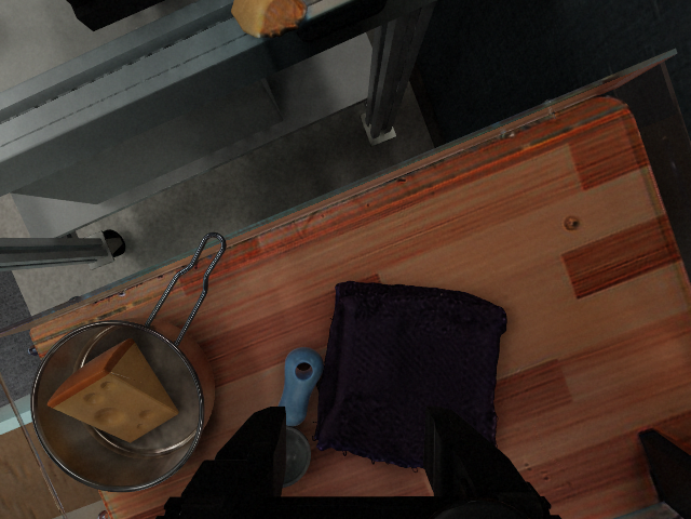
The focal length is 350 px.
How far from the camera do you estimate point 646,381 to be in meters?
0.218

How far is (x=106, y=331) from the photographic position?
22.2cm

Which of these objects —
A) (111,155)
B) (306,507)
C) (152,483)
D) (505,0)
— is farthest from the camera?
(111,155)

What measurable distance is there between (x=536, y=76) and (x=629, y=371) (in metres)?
0.311

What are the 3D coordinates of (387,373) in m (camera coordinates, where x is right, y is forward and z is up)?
(0.024, 0.205, -0.067)

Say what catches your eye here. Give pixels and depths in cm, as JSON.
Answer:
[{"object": "scoop spoon", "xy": [301, 391], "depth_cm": 20.5}, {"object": "silver metal pan", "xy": [185, 380], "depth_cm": 22.3}, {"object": "cheese block", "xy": [114, 404], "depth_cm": 20.3}, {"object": "dark purple folded towel", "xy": [412, 356], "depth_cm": 20.8}]

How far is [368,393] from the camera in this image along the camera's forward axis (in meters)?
0.205

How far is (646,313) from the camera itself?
0.708 ft

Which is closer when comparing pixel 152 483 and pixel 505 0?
pixel 152 483

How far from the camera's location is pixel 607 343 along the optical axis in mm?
217

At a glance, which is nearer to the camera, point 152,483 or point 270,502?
point 270,502

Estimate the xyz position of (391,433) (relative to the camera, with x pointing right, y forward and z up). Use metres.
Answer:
(0.028, 0.211, -0.105)

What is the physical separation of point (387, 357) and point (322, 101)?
0.493 metres

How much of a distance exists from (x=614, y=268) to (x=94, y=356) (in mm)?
332

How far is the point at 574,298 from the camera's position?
216mm

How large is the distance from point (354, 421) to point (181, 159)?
1.662 feet

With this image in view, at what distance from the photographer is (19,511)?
1.185 feet

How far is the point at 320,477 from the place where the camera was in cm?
22.6
